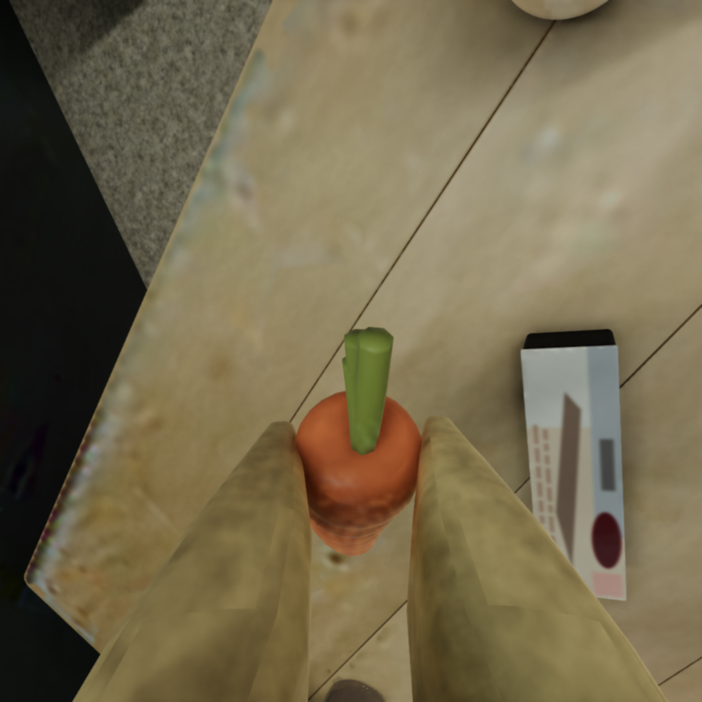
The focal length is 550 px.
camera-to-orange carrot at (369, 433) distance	119 mm.
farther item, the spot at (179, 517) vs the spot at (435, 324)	The spot at (179, 517).
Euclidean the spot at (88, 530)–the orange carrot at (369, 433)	511 mm.
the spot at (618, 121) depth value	283 mm.
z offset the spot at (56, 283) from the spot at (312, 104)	501 mm.
